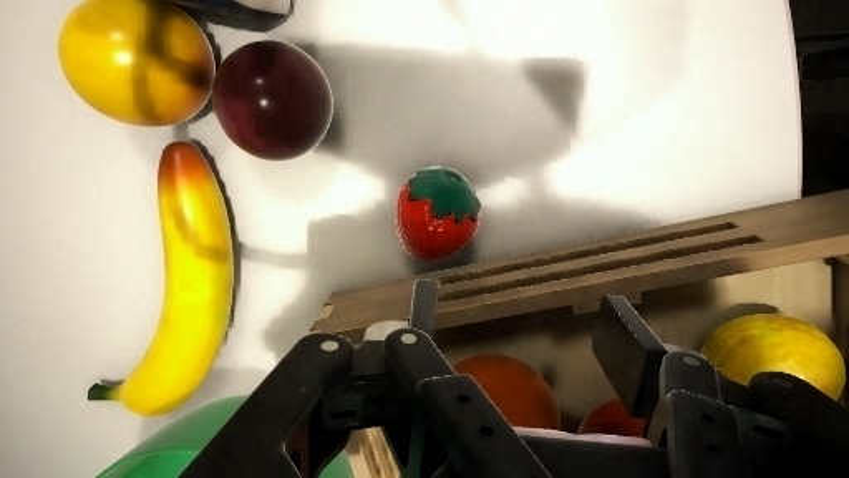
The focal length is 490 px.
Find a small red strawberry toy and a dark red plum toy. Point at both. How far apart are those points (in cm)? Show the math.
Small red strawberry toy: at (426, 228), depth ≈ 22.6 cm
Dark red plum toy: at (269, 120), depth ≈ 21.0 cm
Offset in the image plane ≈ 8.2 cm
Depth offset = 22.6 - 21.0 = 1.6 cm
Total distance = √(offset in the image plane² + depth offset²) = √(8.2² + 1.6²) = 8.4 cm
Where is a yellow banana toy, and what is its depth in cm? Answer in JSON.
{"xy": [204, 326], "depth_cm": 26.4}
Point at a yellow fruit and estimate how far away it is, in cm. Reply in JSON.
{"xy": [151, 77], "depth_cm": 20.6}
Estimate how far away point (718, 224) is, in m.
0.248
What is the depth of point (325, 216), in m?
0.274
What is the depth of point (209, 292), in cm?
25.9
